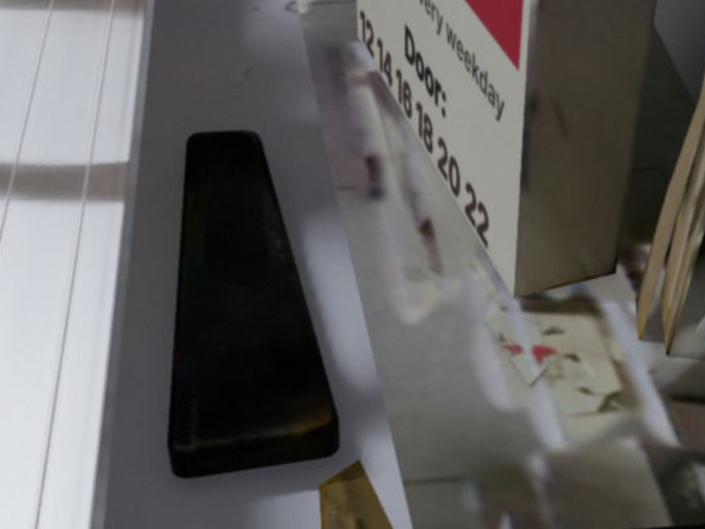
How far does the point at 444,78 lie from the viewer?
192.4cm

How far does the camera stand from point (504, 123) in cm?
170.9

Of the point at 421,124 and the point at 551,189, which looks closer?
the point at 551,189

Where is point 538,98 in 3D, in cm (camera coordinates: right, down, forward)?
(22.7, -20.3, 162.6)

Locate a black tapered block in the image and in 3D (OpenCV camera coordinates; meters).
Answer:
[228, 273], at (-0.042, 0.003, 0.447)

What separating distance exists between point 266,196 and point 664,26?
1964mm

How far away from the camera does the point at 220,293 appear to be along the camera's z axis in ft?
1.441

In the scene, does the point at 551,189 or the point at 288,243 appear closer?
the point at 288,243

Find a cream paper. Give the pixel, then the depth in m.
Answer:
[513,338], 1.739 m

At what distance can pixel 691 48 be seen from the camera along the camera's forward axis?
2.168m

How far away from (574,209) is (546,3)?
313 millimetres

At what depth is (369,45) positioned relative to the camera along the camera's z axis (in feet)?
7.599

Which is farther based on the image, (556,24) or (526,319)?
(526,319)

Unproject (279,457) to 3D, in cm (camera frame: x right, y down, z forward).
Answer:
(-2.2, 5.7, 39.3)

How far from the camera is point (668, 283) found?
1.751 m

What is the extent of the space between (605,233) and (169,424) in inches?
57.36

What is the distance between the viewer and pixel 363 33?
234.3cm

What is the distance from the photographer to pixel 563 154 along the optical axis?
1.690m

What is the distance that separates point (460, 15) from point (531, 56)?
23.8 cm
